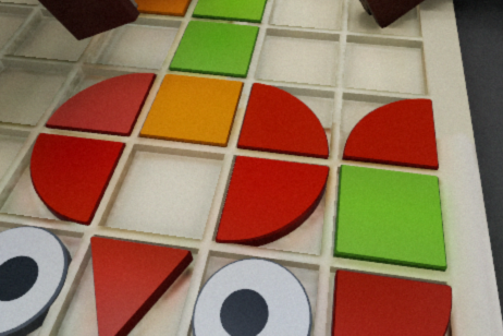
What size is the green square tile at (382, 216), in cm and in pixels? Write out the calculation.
Real size ~ 2.6 cm
Edges: (336, 211), (442, 223)
Apparent size = sqrt((442 - 336)**2 + (223 - 211)**2) = 107 px
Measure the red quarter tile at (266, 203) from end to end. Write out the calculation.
Real size ~ 2.3 cm
Edges: (225, 198), (314, 209)
Apparent size = sqrt((314 - 225)**2 + (209 - 198)**2) = 90 px
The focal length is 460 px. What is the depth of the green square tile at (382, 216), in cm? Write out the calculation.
Distance from the camera = focal length * real size / apparent size = 460 * 2.6 / 107 = 11.2 cm
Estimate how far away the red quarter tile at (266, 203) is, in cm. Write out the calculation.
Distance from the camera = focal length * real size / apparent size = 460 * 2.3 / 90 = 11.8 cm
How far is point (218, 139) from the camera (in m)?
0.130
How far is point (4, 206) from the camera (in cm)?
12.2
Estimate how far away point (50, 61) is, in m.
0.154
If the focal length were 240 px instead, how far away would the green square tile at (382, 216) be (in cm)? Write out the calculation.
Distance from the camera = focal length * real size / apparent size = 240 * 2.6 / 107 = 5.8 cm
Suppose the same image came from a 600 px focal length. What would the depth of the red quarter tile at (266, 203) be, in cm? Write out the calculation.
Distance from the camera = focal length * real size / apparent size = 600 * 2.3 / 90 = 15.3 cm
